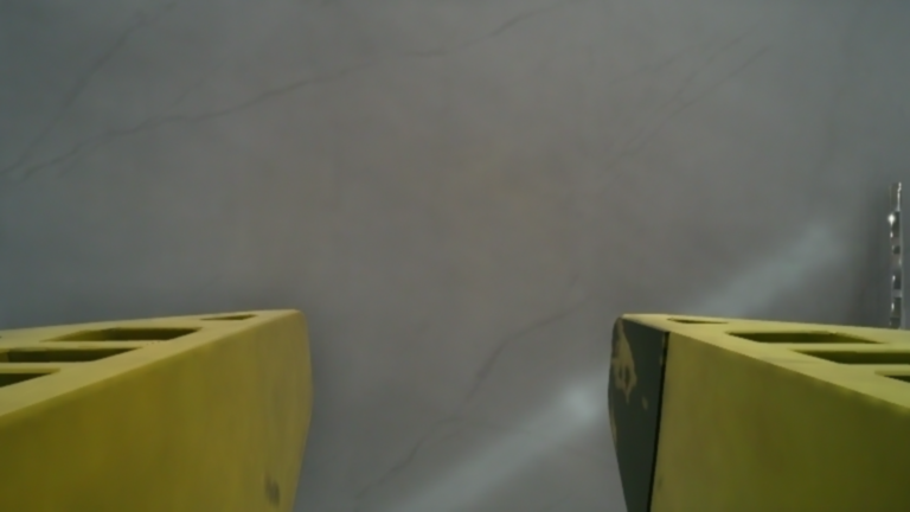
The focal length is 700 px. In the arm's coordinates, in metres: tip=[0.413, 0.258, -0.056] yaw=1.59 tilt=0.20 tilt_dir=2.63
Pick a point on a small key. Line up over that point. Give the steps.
Small key: pixel (897, 238)
Spot straight below the gripper: (437, 290)
Offset right in the image ≈ 0.081 m
Offset up in the image ≈ 0.009 m
Image right, in the arm's axes = (cos(yaw), sin(yaw)) = (cos(1.59), sin(1.59)) = (-0.019, 1.000)
Image up, in the arm's axes = (-sin(yaw), cos(yaw)) = (-1.000, -0.019)
Move = offset right * image right + offset up * image up = 0.081 * (-0.019, 1.000) + 0.009 * (-1.000, -0.019) = (-0.011, 0.081) m
Goal = tip + move = (0.413, 0.258) + (-0.011, 0.081) = (0.402, 0.339) m
Distance to move = sqrt((-0.011)^2 + 0.081^2) = 0.082 m
Lined up already (within 0.02 m)? 0.082 >= 0.02, so no
